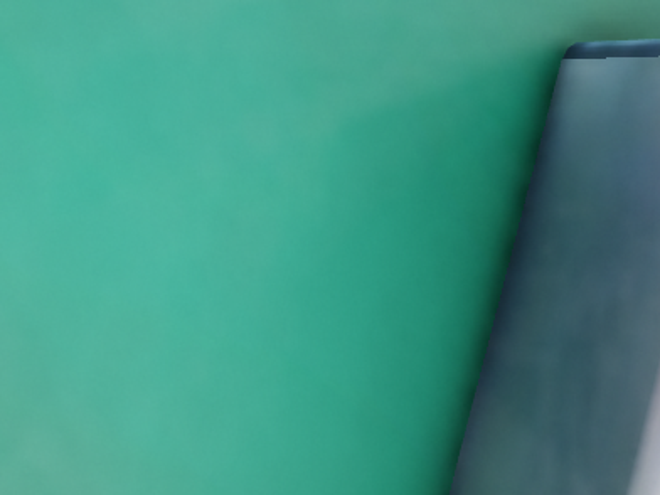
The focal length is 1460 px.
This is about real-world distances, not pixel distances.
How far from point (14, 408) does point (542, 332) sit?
0.247 feet

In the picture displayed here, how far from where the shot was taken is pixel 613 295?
0.651 ft

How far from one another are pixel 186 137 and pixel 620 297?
6.1cm

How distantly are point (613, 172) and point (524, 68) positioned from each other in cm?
2.2

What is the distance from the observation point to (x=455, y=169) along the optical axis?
8.26 inches

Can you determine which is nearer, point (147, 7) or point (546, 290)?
point (147, 7)

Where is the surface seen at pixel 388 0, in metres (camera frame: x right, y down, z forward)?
(0.008, -0.034, 0.201)

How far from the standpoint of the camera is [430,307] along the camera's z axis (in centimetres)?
20.9

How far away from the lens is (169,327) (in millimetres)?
185

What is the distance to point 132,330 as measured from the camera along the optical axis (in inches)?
7.17

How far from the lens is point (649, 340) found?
192 mm

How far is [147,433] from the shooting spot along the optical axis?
0.605 feet

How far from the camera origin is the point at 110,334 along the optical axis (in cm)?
18.0

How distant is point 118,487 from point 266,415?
23mm

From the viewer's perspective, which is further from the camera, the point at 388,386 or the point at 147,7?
the point at 388,386

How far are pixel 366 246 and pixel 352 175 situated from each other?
10mm

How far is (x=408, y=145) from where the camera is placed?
20.5cm

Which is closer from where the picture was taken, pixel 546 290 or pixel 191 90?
pixel 191 90

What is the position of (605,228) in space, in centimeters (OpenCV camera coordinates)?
(3.7, -0.3, 20.3)

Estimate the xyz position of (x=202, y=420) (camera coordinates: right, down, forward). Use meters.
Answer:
(-0.016, 0.022, 0.189)
